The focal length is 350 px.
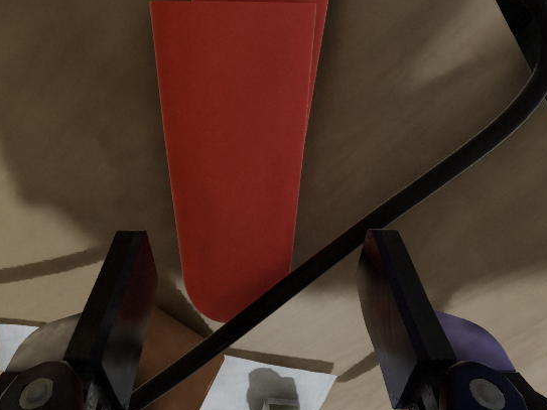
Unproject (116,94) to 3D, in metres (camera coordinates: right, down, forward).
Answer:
(-0.057, -0.040, 0.123)

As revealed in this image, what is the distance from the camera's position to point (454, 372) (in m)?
0.061

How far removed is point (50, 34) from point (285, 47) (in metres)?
0.085

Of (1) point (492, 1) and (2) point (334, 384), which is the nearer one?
(1) point (492, 1)

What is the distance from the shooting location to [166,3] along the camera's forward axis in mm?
78

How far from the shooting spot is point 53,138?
0.423 ft

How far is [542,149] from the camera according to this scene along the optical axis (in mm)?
148

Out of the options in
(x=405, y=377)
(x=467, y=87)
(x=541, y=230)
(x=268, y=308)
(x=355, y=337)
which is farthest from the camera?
(x=355, y=337)

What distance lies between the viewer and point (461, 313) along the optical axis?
190 mm

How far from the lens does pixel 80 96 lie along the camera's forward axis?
12.3 cm

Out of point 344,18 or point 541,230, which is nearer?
point 344,18

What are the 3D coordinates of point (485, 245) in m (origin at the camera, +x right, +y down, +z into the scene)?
(0.098, 0.019, 0.169)

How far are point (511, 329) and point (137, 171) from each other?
21.0cm

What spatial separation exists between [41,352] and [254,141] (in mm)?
67

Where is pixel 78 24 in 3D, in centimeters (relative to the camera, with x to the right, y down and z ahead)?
(-6.5, -6.0, 11.2)

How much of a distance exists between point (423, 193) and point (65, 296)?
16.5cm

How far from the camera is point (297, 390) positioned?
205mm

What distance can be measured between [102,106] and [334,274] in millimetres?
125

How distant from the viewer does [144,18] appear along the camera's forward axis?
0.113 meters

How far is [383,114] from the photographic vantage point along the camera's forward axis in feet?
0.445

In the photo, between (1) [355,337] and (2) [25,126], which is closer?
(2) [25,126]

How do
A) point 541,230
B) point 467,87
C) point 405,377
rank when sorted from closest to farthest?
point 405,377 < point 467,87 < point 541,230

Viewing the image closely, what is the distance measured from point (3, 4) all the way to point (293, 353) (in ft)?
0.648
